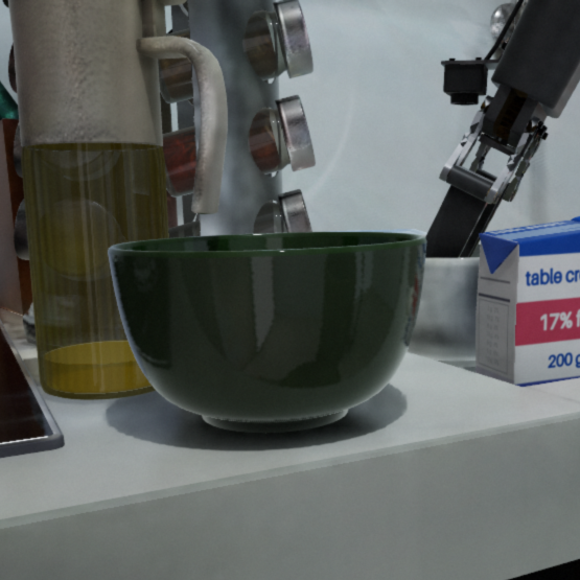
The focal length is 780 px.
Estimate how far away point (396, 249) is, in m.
0.269
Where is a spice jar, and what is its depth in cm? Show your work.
Location: (267, 148)
Opposite edges: (247, 144), (309, 129)
Size in pixels = sqrt((309 - 247)^2 + (144 - 129)^2) = 64 px
Actual size: about 4.0 cm
Distance = focal length * actual size / size in pixels = 780 * 4.0 / 64 = 48.8 cm
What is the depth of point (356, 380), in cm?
27.6
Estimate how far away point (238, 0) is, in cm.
47.0
